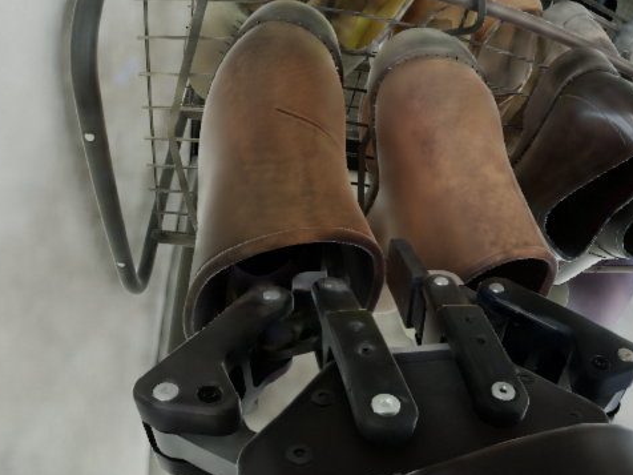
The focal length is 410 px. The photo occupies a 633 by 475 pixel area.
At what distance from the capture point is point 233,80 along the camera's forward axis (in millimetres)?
171

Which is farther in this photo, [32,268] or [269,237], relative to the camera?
[32,268]

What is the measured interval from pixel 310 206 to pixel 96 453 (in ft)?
0.892

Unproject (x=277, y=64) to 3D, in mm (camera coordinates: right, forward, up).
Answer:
(-17, 170, 76)

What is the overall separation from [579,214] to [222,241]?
1.107 ft

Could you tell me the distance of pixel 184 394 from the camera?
0.082 metres

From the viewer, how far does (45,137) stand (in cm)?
16.6

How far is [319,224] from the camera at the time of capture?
0.127m

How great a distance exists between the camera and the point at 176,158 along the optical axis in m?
0.270

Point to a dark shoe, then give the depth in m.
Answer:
(605,164), 0.224 m

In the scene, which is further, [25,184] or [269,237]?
[25,184]

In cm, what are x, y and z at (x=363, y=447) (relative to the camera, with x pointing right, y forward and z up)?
(0.9, 7.2, -4.0)

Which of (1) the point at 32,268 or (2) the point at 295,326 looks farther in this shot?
(1) the point at 32,268

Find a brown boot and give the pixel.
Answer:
(257, 91)

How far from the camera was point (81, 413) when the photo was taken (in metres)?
0.232

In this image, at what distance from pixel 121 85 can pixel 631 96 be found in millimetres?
364

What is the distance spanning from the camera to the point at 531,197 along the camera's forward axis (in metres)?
0.290

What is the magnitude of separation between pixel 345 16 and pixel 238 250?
0.371 meters

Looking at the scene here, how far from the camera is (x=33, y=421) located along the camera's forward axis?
6.24 inches
